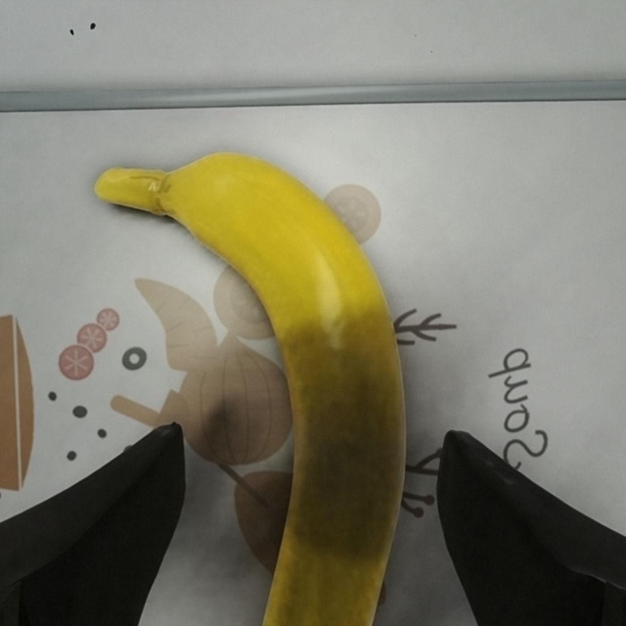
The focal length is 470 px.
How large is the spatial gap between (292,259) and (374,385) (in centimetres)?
3.9

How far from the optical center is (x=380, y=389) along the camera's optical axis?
0.12m

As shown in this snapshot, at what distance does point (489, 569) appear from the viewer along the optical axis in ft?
0.29

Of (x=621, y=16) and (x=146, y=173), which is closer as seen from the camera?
(x=146, y=173)

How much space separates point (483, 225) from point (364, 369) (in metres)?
0.07

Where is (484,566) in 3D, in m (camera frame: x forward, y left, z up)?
(0.090, -0.033, -0.048)

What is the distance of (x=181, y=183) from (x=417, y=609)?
6.26 inches

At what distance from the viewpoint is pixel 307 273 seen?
124 mm

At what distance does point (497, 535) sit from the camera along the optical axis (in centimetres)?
8.4

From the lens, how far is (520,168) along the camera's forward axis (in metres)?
0.16

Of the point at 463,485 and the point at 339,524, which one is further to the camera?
the point at 339,524

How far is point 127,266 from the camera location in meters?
0.16

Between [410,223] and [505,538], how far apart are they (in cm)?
10.4

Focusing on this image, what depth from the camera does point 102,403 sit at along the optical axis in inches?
6.28

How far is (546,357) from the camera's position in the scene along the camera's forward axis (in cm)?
15.9

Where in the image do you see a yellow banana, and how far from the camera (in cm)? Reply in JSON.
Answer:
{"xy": [263, 205], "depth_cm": 12.6}

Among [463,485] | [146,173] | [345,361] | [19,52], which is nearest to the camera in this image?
[463,485]

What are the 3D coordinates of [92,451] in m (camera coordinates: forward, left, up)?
(0.160, 0.075, -0.047)
